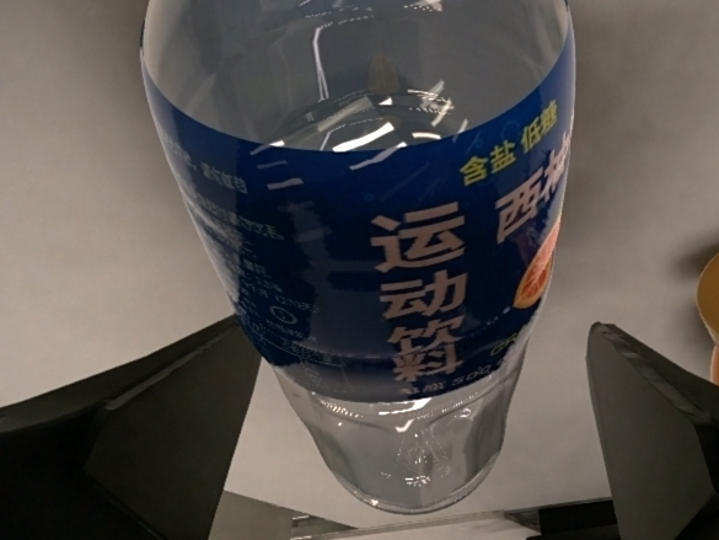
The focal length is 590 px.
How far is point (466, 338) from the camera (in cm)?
10.0
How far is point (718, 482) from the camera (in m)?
0.080
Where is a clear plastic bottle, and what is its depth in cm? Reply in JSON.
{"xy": [343, 204], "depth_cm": 6.8}
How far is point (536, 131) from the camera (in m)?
0.072
